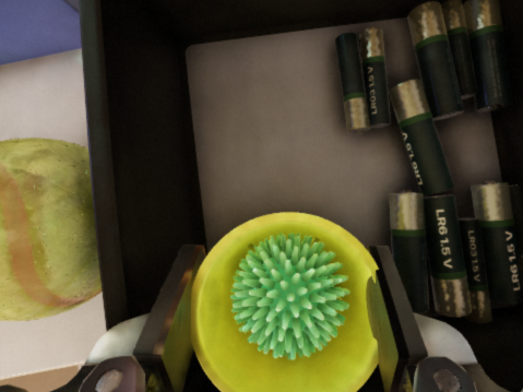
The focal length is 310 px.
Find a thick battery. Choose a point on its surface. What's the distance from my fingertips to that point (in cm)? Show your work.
Where the fingertips would meet: pixel (286, 258), depth ~ 11.2 cm
Thick battery: pixel (504, 276), depth ~ 12.7 cm
Ahead = object depth - fingertip depth = 12.7 - 11.2 = 1.5 cm
Right of the fingertips ~ 8.9 cm
Down from the fingertips ~ 1.1 cm
Straight-line distance = sqrt(ahead**2 + right**2 + down**2) = sqrt(1.5**2 + 8.9**2 + 1.1**2) = 9.1 cm
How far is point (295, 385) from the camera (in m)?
0.100
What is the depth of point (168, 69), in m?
0.136
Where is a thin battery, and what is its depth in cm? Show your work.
Location: (345, 66)
Edges: (345, 32), (359, 133)
Apparent size = sqrt((359 - 345)**2 + (133 - 32)**2) = 102 px
Physical size ~ 4.4 cm
Depth = focal length * physical size / apparent size = 310 * 4.4 / 102 = 13.4 cm
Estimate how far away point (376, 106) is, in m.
0.135
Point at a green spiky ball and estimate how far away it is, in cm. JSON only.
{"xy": [274, 305], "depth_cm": 9.2}
